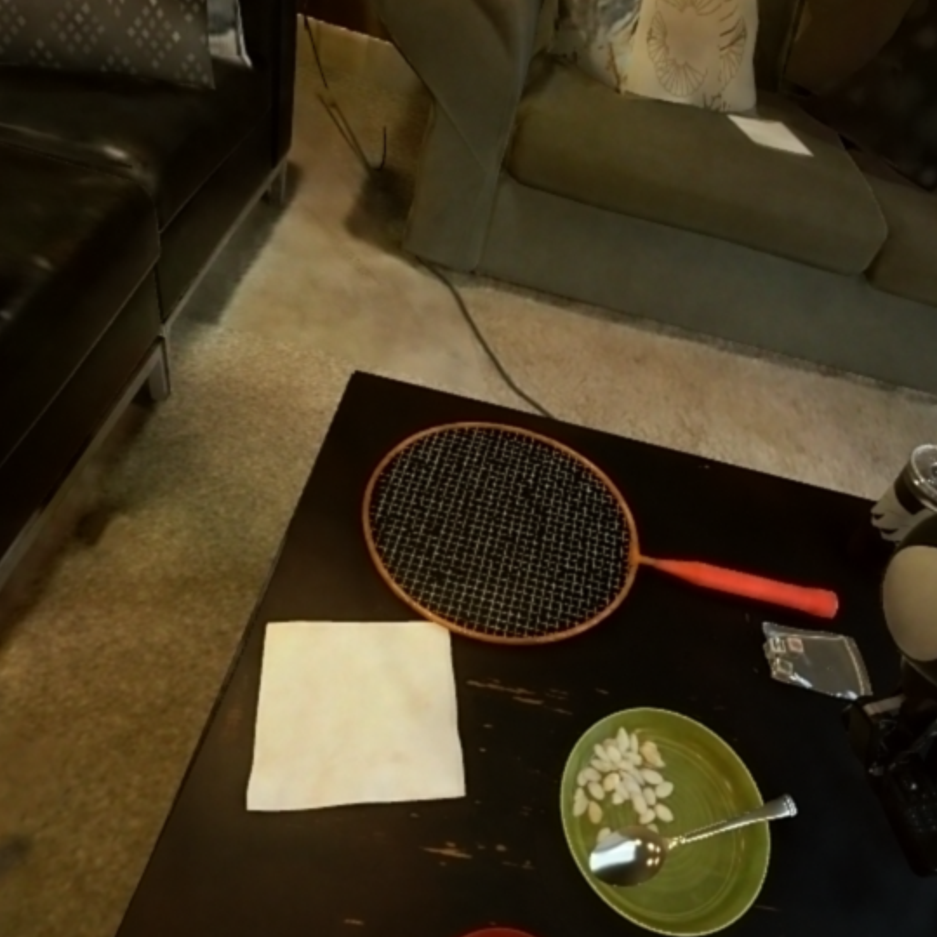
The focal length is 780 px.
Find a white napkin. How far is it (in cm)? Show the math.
Location: (348, 729)
Endpoints: (257, 716), (456, 716)
Span in the image = 456 - 257 = 199 px
Physical span ≈ 16.4 cm
Distance from the camera = focal length · physical span / span in the image = 780 · 16.4 / 199 = 64.3 cm
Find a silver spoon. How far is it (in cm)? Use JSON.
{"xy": [633, 857], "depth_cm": 63.5}
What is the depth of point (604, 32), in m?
1.604
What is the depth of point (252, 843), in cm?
57.4
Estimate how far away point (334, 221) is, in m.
1.836
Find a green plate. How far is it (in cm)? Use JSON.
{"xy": [704, 776], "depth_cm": 70.3}
